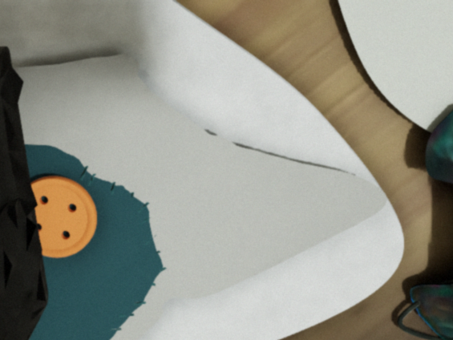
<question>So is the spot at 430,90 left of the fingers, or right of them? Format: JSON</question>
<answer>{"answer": "right"}</answer>
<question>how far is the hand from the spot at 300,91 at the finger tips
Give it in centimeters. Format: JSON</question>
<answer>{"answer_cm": 8.5}</answer>
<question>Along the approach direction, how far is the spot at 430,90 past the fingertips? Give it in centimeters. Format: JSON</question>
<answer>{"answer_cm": 8.1}</answer>
